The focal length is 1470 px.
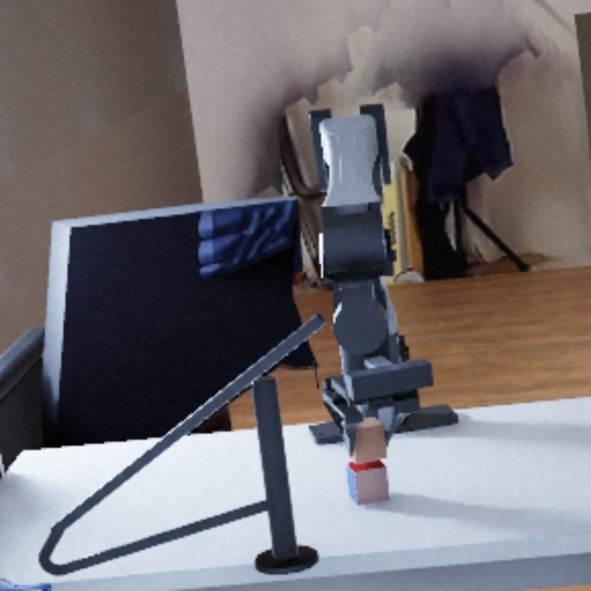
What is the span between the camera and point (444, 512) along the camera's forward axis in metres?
1.656

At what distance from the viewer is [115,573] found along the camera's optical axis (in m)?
1.591

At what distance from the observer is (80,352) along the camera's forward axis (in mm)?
2449

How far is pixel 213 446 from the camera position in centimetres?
201.9

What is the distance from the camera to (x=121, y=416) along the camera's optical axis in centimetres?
246.7

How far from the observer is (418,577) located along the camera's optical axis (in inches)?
62.68

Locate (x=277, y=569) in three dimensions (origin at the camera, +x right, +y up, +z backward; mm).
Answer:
(-20, -287, -1526)

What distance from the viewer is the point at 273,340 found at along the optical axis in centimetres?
242.5

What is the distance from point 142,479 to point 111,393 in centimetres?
56.4

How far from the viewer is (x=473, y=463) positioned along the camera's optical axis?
5.959 ft

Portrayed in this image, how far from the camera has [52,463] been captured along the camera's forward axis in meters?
2.034

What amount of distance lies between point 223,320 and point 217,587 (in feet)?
2.828

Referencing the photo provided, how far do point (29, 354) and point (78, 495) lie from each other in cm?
69.4

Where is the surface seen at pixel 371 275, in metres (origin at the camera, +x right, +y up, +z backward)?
(0.082, 0.022, -1.601)

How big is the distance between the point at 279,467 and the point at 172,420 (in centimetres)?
95.6

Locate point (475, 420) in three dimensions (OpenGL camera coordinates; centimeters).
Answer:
(24.6, -17.0, -199.7)

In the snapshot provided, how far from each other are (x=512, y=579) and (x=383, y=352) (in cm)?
28.8
